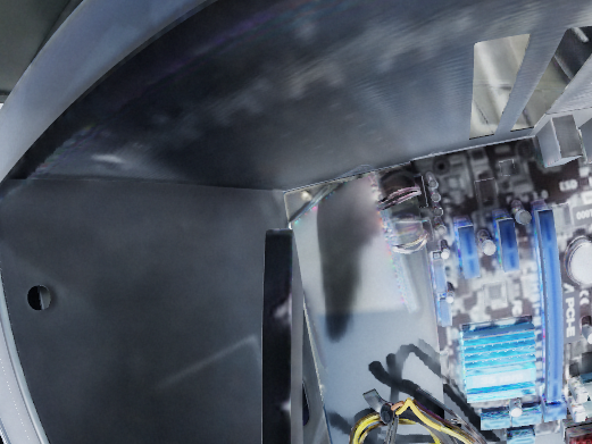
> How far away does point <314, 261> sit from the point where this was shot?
Approx. 208 mm.
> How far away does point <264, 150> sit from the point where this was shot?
Approx. 116 mm.
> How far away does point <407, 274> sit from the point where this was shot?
Approx. 183 mm.
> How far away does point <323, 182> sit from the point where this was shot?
Approx. 212 mm.
